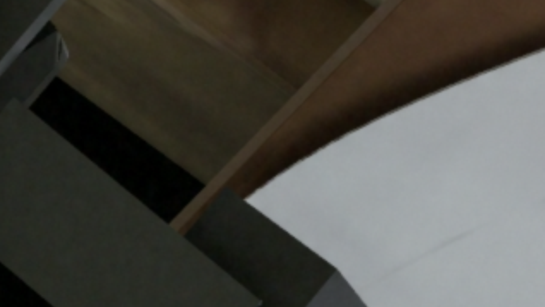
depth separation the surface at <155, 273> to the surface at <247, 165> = 16.4 centimetres
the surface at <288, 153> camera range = 38.6 centimetres
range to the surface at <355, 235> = 38.6 centimetres
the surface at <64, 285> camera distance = 22.6 centimetres
